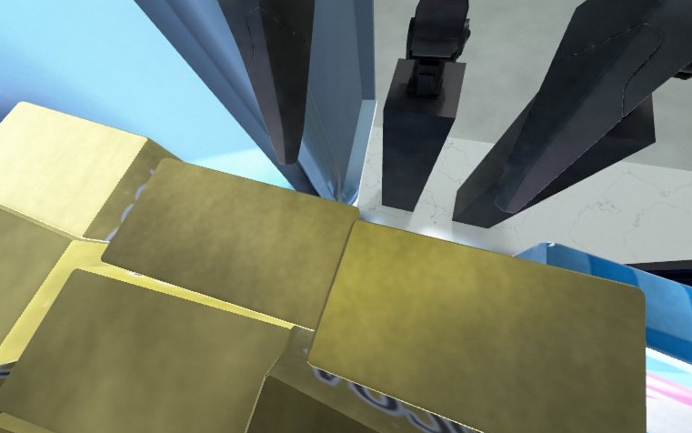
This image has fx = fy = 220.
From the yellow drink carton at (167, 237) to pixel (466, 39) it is 45 centimeters.
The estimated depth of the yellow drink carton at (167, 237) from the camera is 5 centimeters.
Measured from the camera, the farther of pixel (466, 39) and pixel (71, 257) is pixel (466, 39).
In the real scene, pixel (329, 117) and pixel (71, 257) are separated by 43 centimeters, point to point.
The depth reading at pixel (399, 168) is 64 centimeters.
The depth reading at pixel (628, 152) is 38 centimeters.
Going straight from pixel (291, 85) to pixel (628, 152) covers 59 centimeters.
